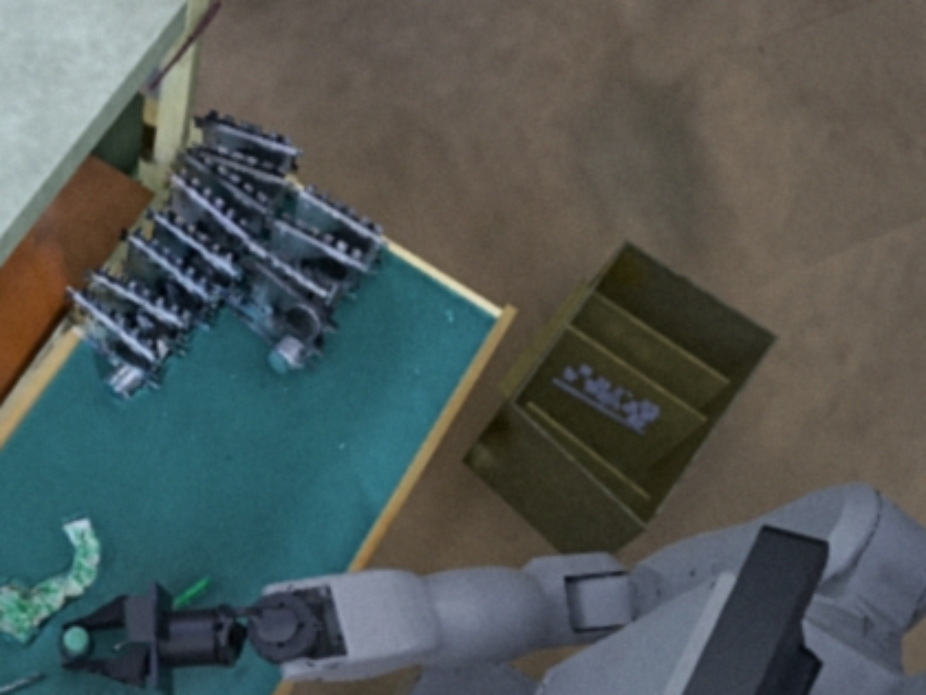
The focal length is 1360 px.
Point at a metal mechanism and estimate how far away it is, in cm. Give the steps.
Pixel: (267, 309)
Endpoints: (242, 289), (323, 354)
Span in the image = √((323 − 242)² + (354 − 289)²) = 104 px
Actual span ≈ 11.3 cm
Distance from the camera = focal length × actual span / span in the image = 1360 × 11.3 / 104 = 147.8 cm
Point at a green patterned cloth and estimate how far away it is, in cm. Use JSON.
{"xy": [20, 612], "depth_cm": 135.7}
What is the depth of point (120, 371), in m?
1.428
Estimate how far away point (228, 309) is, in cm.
151.2
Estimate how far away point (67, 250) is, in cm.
149.0
